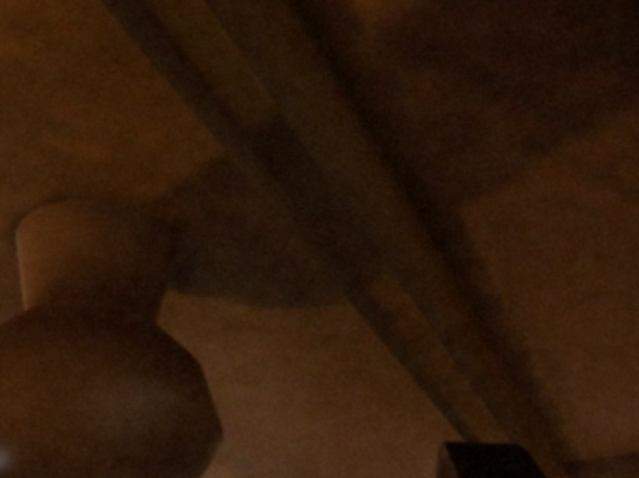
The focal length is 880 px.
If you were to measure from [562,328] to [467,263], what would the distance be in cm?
2.5

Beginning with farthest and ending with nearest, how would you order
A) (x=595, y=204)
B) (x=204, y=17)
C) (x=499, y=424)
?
(x=499, y=424) → (x=595, y=204) → (x=204, y=17)

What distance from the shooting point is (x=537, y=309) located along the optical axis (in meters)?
0.125

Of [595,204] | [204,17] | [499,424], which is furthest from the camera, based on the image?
[499,424]

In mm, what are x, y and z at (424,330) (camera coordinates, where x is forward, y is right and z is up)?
(111, 13, -12)

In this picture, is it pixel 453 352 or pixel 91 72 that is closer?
pixel 91 72

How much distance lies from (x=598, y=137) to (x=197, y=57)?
0.147ft

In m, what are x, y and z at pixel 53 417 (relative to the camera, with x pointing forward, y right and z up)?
(0.065, -0.020, -0.014)

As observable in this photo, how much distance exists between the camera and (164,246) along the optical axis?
8.4 centimetres

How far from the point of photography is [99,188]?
7.8 centimetres

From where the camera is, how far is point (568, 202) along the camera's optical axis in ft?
0.335

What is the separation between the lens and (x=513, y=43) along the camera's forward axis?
8.1 centimetres

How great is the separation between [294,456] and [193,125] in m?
0.083

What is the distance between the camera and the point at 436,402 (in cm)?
12.5

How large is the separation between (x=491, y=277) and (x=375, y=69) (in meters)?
0.043

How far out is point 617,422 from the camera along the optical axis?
0.163m

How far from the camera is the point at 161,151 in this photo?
7.4cm

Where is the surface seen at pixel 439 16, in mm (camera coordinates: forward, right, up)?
(78, 10, 19)

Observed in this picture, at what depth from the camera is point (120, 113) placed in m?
0.070

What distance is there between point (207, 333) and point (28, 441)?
40mm

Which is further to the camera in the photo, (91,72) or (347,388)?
(347,388)

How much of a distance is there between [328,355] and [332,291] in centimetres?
1.6
